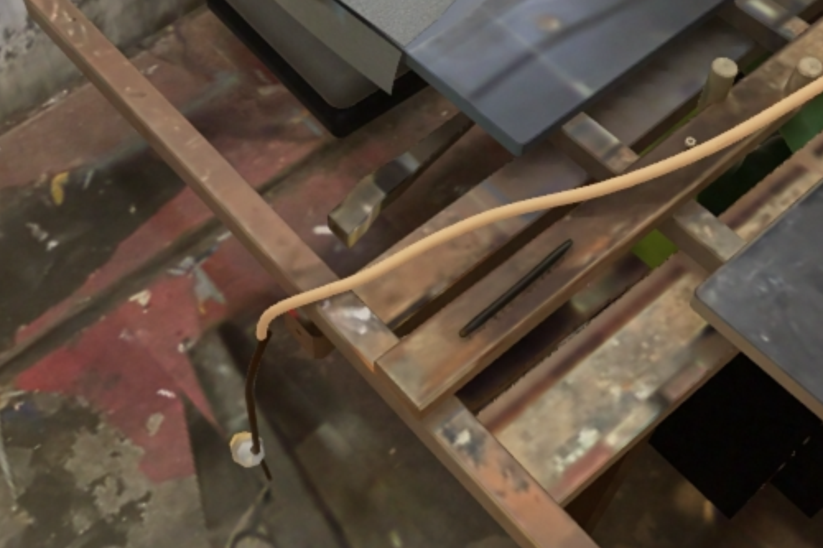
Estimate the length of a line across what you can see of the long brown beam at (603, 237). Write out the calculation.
Actual size: about 5.8 cm
Edges: (577, 205), (619, 258)
Size in the image = sqrt((619 - 577)^2 + (258 - 205)^2) = 68 px
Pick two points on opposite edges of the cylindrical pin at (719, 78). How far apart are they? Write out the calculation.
Actual size: about 4.4 cm
Edges: (711, 103), (727, 59)
Size in the image = sqrt((727 - 711)^2 + (103 - 59)^2) = 47 px
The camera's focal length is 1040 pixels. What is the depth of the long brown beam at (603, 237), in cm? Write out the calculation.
Depth = focal length * actual size / size in the image = 1040 * 5.8 / 68 = 88.7 cm
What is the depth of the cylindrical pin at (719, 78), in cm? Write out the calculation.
Depth = focal length * actual size / size in the image = 1040 * 4.4 / 47 = 97.4 cm
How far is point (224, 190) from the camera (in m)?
0.975
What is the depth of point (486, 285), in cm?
87.6
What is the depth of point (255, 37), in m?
2.145
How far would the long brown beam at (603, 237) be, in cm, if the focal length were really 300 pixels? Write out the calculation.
Depth = focal length * actual size / size in the image = 300 * 5.8 / 68 = 25.6 cm
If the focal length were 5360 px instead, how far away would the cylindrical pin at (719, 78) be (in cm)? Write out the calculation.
Depth = focal length * actual size / size in the image = 5360 * 4.4 / 47 = 501.8 cm
